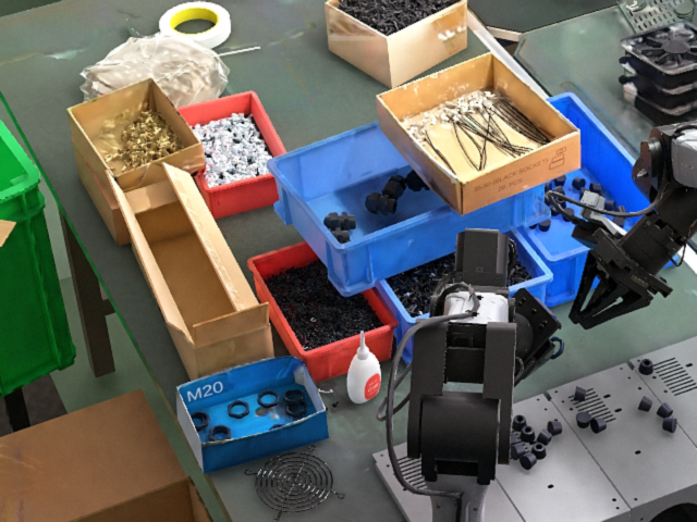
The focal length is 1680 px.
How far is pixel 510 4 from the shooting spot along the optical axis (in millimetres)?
2683

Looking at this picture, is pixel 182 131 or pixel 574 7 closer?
pixel 182 131

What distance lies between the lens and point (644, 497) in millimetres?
1909

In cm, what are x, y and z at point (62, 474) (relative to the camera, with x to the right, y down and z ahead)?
(-38.4, 28.7, 225.8)

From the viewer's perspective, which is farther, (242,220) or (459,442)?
(242,220)

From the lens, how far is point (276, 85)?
2552mm

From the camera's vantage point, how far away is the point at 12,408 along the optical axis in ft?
8.88

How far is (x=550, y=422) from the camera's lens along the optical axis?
1.98m

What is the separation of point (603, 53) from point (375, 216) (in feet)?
1.94

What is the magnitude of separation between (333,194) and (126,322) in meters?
0.32

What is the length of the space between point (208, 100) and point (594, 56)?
59.9 cm

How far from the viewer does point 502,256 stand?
5.909 feet

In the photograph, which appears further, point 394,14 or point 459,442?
point 394,14

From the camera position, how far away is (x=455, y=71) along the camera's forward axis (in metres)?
2.19

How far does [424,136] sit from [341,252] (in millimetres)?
229

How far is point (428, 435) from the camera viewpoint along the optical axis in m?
1.47

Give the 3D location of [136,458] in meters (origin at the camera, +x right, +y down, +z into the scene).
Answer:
(-0.287, 0.268, 2.279)
